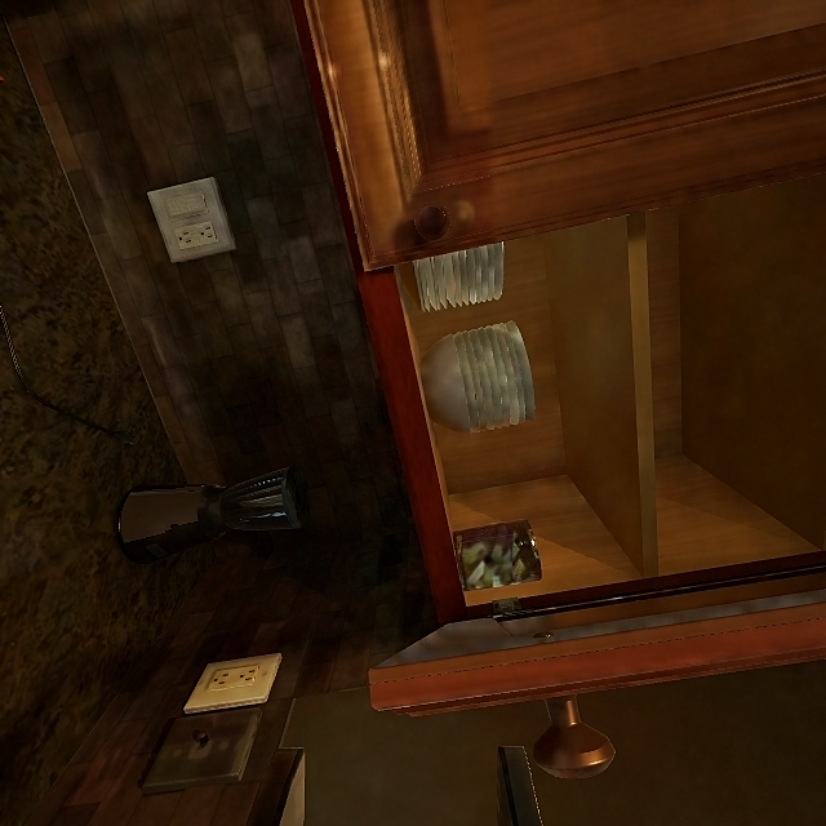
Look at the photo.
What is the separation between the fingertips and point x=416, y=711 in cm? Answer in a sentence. Distance from the claw tips to point x=416, y=711 is estimated at 5.2 cm.
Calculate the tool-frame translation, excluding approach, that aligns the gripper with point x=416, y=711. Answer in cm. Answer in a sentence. In the tool frame, pointing the fingers straight at point x=416, y=711 calls for a shift of 0.4 cm to the right and 2.3 cm down.
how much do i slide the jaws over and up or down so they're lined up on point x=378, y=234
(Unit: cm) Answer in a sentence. To center point x=378, y=234 on the tool axis, the gripper moves 2.8 cm to the left and 22.3 cm up.
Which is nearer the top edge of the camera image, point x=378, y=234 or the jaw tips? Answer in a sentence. Point x=378, y=234 is nearer the top of the camera image than the jaw tips.
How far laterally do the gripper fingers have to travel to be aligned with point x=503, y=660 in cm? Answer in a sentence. The sideways correction needed to align the end effector with point x=503, y=660 is 3.6 cm to the right.
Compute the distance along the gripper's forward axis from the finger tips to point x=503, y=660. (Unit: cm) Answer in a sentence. Only counting the approach direction, point x=503, y=660 is forward of the fingertip plane by 4.5 cm.
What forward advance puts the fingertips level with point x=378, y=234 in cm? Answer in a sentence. To be level with point x=378, y=234, the gripper must still advance 30.9 cm.
